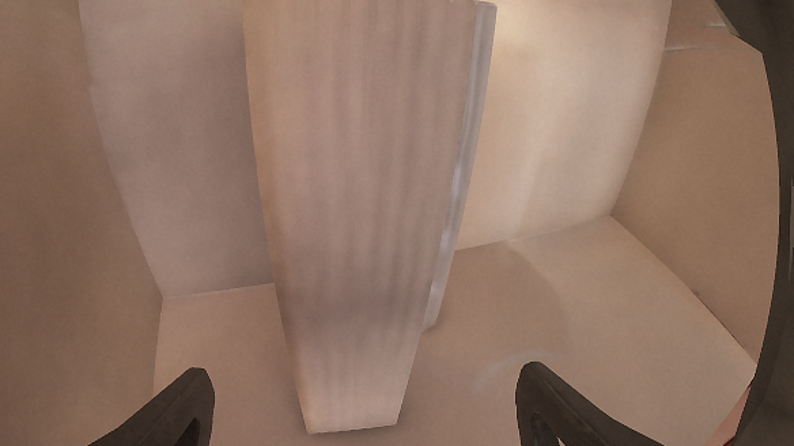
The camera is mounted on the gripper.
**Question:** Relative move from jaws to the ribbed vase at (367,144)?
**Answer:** Right: 0.0 cm, up: 6.2 cm, forward: 2.5 cm

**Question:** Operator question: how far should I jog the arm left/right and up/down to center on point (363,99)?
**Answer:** Left: 0.1 cm, up: 7.4 cm

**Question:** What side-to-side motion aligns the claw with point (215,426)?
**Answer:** Left: 8.9 cm

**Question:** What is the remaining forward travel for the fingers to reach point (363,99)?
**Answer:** About 2.4 cm

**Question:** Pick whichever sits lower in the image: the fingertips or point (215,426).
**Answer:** Point (215,426)

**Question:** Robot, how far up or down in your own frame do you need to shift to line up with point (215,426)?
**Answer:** Down: 11.2 cm

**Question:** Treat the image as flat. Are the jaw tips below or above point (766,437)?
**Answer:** Above

